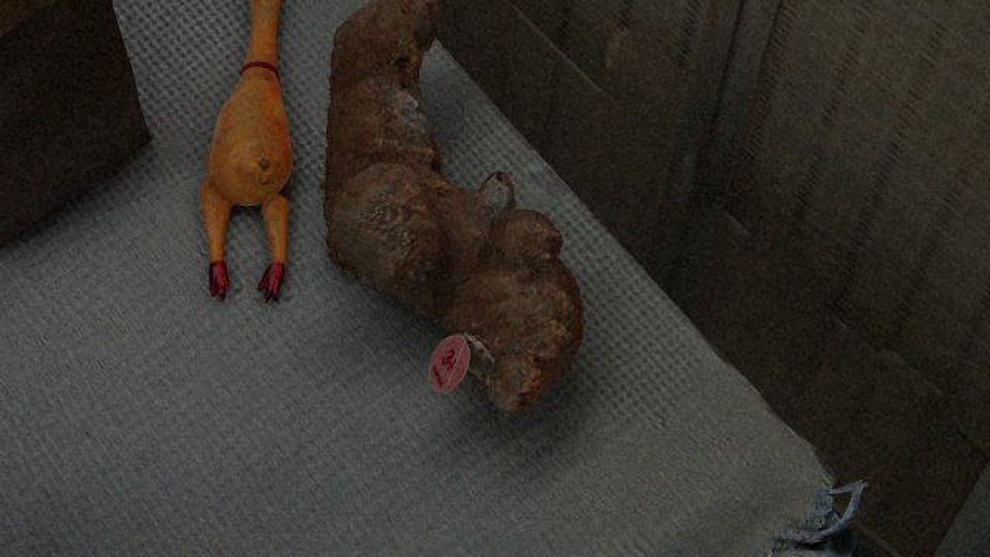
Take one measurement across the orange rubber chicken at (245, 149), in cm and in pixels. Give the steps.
Actual size ≈ 7.0 cm
Edge pixels: (209, 147), (292, 152)
Size in the image = √((292 − 209)² + (152 − 147)²) = 83 px
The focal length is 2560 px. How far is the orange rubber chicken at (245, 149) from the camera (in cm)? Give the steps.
Distance = focal length × actual size ÷ size in the image = 2560 × 7.0 ÷ 83 = 215.9 cm
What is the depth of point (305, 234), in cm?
213.6
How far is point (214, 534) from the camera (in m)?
2.020
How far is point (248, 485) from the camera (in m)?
2.039
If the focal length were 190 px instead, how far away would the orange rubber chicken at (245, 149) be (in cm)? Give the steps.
Distance = focal length × actual size ÷ size in the image = 190 × 7.0 ÷ 83 = 16.0 cm
